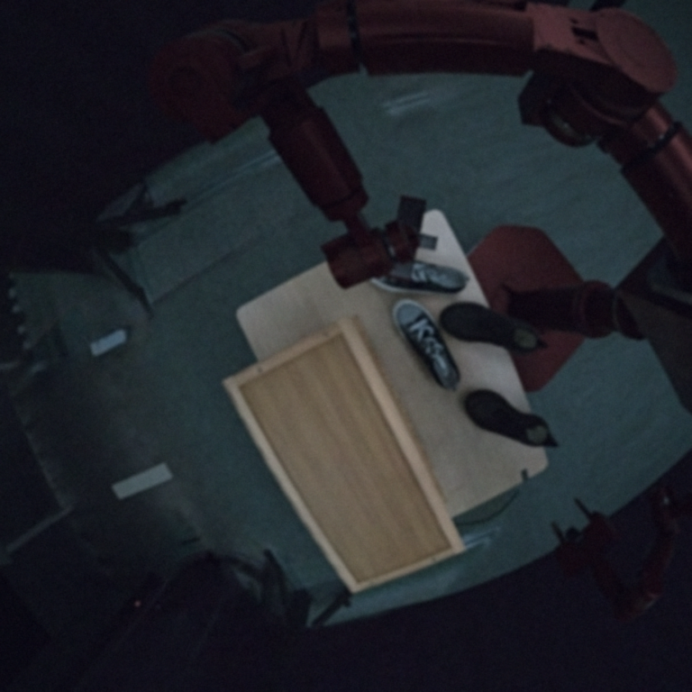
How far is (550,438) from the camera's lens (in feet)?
2.719

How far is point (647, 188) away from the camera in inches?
8.91

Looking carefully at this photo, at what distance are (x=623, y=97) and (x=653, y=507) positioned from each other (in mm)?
840

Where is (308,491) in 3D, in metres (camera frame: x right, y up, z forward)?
(-0.062, -0.241, 0.558)

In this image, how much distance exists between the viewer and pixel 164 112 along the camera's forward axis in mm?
194

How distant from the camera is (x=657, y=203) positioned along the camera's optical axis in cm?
22.7

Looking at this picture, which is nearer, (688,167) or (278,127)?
(688,167)

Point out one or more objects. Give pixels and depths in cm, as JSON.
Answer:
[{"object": "dark sneaker", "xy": [512, 332], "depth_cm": 81.1}]

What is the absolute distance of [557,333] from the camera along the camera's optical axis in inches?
46.72

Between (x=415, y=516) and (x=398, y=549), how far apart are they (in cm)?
7.5

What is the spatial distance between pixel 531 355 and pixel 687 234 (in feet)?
3.479

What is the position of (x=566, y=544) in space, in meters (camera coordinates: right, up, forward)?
(0.489, -0.441, 0.604)

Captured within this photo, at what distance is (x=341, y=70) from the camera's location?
209 mm

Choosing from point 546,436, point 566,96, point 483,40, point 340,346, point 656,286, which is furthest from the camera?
point 546,436

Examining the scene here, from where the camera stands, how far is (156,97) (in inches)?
7.24

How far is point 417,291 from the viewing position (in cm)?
85.9

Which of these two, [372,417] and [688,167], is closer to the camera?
[688,167]

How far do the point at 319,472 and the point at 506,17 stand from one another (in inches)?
23.79
